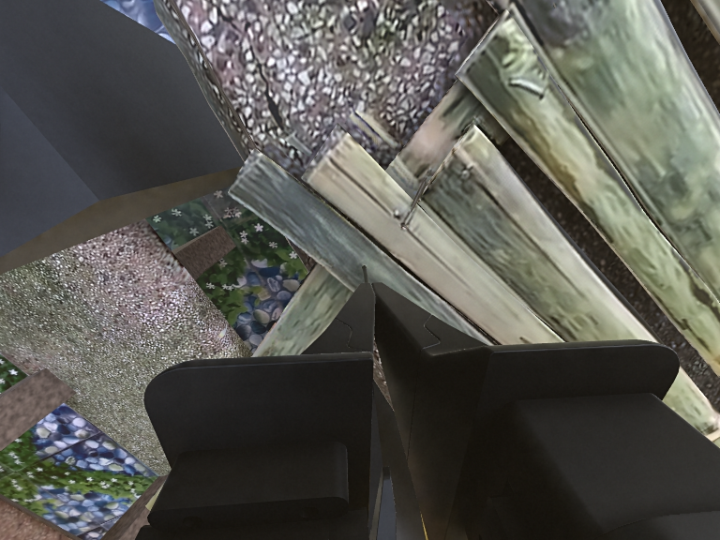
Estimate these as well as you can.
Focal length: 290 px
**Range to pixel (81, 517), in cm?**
114.2 centimetres.

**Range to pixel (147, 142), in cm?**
20.0 centimetres.

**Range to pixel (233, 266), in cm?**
77.9 centimetres.

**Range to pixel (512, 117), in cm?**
11.5 centimetres.

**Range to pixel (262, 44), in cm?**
12.1 centimetres.

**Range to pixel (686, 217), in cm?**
13.7 centimetres.

